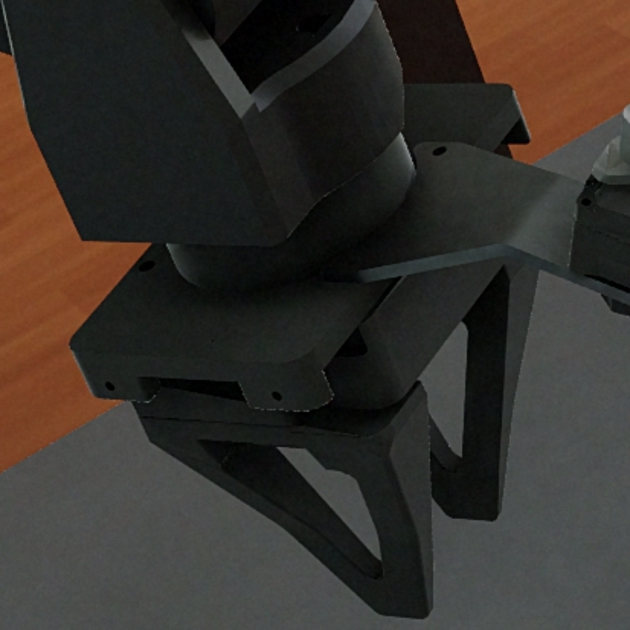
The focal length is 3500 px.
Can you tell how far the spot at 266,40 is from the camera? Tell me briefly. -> The estimated depth of the spot at 266,40 from the camera is 73.2 cm.
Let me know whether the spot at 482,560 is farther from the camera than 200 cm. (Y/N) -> N
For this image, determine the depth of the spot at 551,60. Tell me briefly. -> The spot at 551,60 is at a depth of 269.5 cm.
